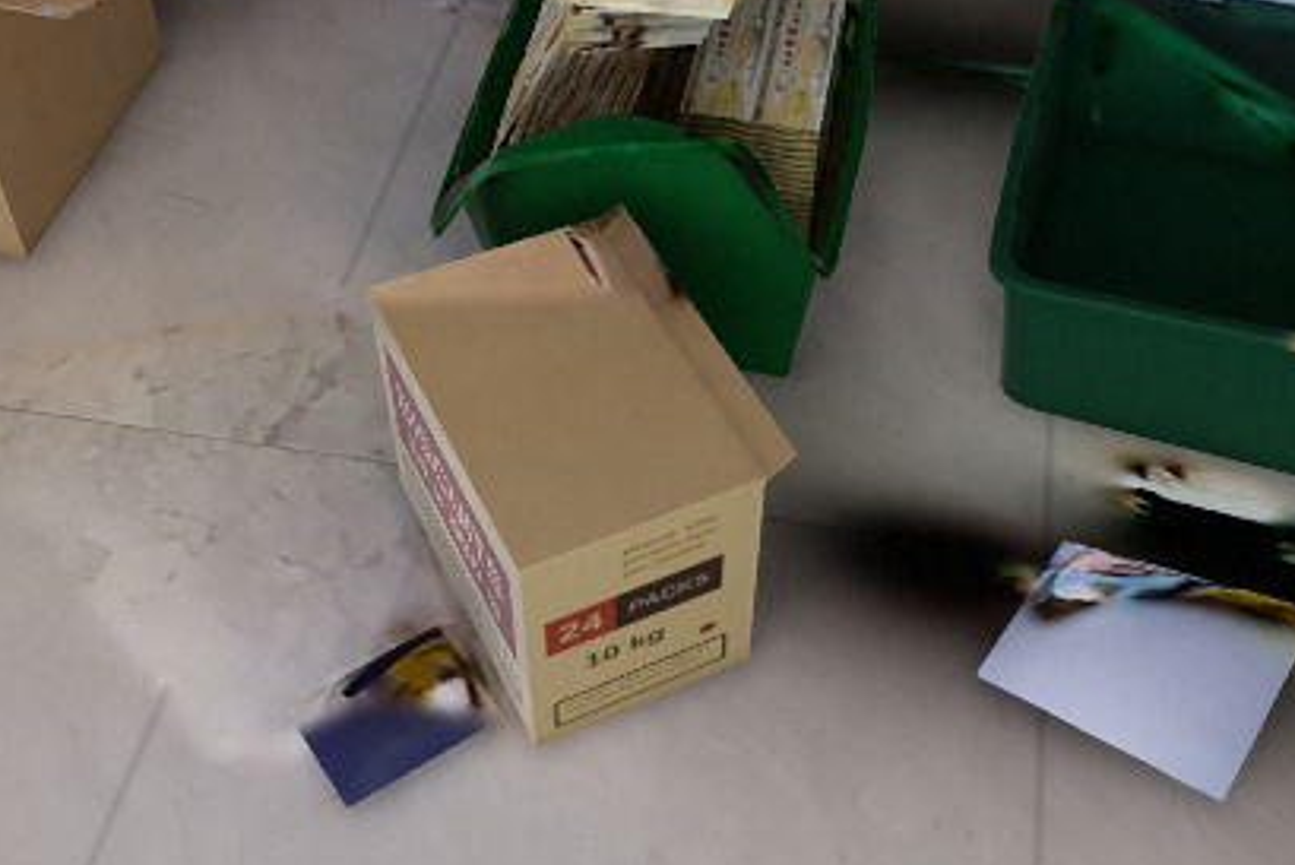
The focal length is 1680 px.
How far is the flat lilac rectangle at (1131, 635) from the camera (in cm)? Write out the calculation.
Physical size ~ 18.1 cm
Opposite edges: (1035, 586), (1269, 706)
Apparent size = sqrt((1269 - 1035)**2 + (706 - 586)**2) = 263 px
Depth = focal length * physical size / apparent size = 1680 * 18.1 / 263 = 115.6 cm
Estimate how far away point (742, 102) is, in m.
1.32
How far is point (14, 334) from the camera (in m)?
1.38
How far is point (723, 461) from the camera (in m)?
1.06
